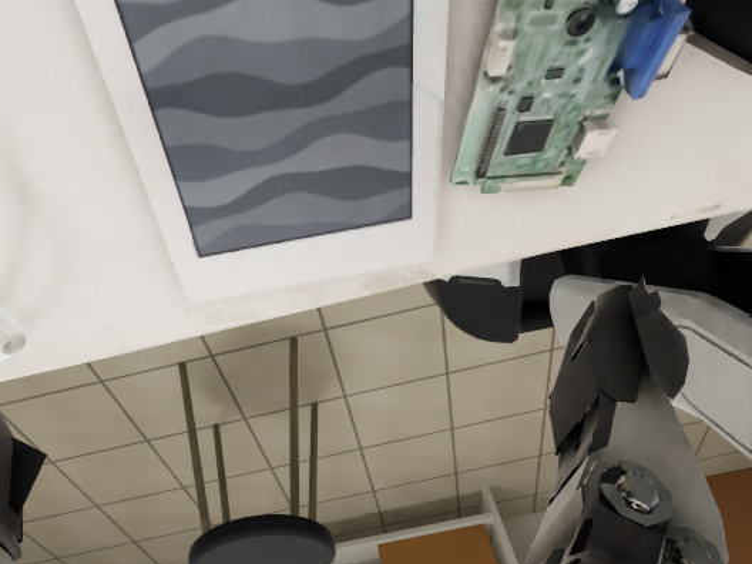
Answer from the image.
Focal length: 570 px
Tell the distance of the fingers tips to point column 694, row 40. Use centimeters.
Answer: 15.7 centimeters
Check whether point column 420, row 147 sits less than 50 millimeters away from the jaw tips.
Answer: no
